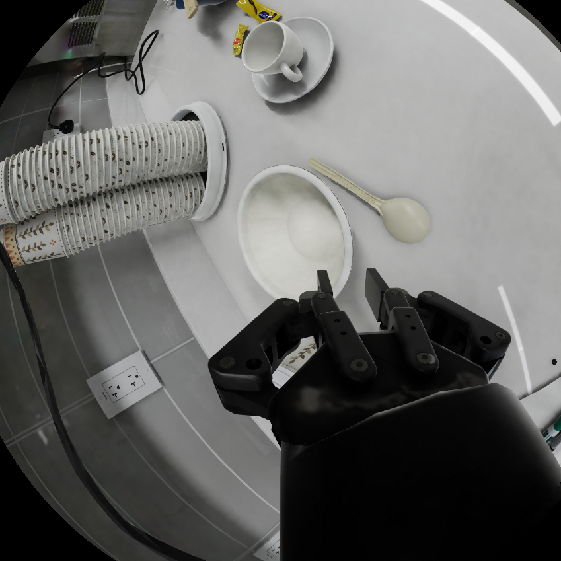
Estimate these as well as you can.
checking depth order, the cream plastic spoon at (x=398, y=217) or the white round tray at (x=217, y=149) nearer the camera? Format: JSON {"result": "cream plastic spoon"}
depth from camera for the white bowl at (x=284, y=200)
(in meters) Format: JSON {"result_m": 0.279}
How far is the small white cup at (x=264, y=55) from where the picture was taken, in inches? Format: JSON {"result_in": 7.3}
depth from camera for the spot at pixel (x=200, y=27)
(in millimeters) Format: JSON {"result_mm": 254}
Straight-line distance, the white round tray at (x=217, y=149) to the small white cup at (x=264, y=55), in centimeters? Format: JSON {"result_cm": 15.7}
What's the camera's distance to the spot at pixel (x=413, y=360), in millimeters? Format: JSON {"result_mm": 68}
